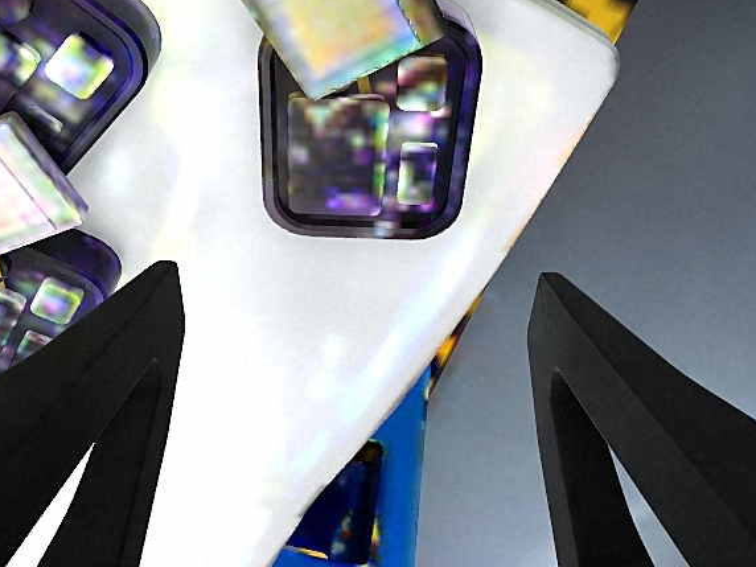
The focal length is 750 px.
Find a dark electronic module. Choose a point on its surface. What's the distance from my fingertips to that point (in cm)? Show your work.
Where the fingertips would meet: pixel (358, 296), depth ≈ 11.7 cm
Dark electronic module: pixel (368, 91), depth ≈ 13.8 cm
Forward = object depth − fingertip depth = 13.8 − 11.7 = 2.1 cm
Right of the fingertips ≈ 0.2 cm
Down from the fingertips ≈ -3.5 cm
Total distance = √(forward² + right² + down²) = √(2.1² + 0.2² + (-3.5)²) = 4.1 cm
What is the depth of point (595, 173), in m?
1.060
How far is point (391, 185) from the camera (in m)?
0.151
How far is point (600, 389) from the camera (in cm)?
8.6
